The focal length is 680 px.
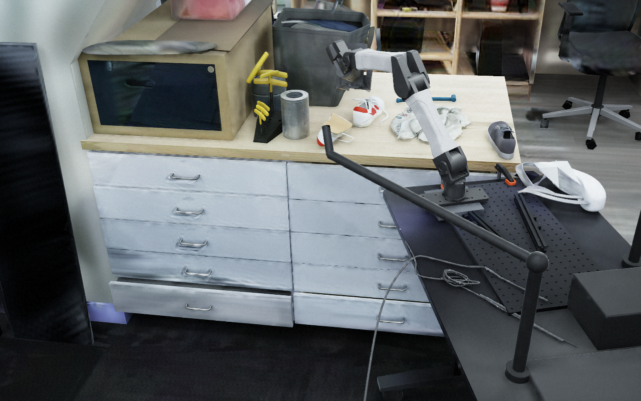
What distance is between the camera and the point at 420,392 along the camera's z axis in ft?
8.391

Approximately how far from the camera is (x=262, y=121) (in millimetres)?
2514

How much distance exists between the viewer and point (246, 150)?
2393 millimetres

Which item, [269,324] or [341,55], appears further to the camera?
[269,324]

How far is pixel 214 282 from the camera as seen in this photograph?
2.727 meters

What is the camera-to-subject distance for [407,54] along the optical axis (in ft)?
6.593

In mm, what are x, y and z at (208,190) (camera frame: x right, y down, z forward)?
(-417, -38, 2516)

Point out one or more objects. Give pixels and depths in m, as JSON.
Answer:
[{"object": "drawer", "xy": [275, 217], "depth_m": 2.518}, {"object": "white red shoe", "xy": [372, 112], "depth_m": 2.560}]

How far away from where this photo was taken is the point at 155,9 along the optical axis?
2.795 metres

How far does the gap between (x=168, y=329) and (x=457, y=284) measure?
5.174 ft

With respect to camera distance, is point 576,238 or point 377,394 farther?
point 377,394

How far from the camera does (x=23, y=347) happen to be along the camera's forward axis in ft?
9.277

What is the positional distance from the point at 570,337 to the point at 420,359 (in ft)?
3.946

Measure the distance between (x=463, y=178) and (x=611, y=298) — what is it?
59.7 cm

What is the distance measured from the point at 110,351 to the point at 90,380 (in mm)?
162

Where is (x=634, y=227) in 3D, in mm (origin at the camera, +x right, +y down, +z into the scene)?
(1615, 138, 3477)

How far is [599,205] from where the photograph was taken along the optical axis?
6.518 feet

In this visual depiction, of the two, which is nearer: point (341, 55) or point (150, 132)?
point (341, 55)
